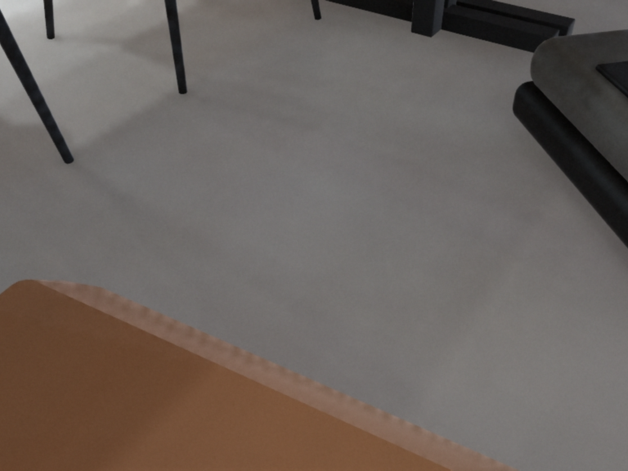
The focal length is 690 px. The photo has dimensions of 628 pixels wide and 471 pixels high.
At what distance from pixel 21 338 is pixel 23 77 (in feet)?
2.970

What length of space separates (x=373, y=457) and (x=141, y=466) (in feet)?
0.230

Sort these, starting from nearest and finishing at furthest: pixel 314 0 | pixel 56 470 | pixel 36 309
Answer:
pixel 56 470, pixel 36 309, pixel 314 0

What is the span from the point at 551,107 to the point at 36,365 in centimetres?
99.4

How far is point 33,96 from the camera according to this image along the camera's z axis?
3.512 ft

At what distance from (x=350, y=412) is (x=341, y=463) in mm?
28

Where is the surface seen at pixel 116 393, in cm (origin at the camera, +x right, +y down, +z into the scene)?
(-6.5, 5.2, 23.1)

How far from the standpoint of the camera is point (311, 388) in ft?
0.831

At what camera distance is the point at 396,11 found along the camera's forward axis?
4.996ft

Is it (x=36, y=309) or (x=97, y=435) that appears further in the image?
(x=36, y=309)

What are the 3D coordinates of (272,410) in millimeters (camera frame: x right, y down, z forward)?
(-13, 57, 225)

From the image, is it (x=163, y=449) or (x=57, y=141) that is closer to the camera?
(x=163, y=449)

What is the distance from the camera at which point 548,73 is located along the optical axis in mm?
1055

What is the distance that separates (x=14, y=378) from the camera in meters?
0.237

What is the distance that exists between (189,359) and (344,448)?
6.4cm

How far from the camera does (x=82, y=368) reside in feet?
0.786

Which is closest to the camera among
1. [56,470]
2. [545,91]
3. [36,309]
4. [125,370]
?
[56,470]

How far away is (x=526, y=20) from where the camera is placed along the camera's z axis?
4.733ft

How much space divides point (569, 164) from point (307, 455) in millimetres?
908

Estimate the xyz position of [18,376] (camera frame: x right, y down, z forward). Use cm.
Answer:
(-10.0, 4.8, 23.7)

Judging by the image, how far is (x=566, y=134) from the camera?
3.387 feet

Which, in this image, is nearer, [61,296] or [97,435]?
[97,435]

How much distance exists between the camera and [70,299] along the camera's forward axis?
264 mm
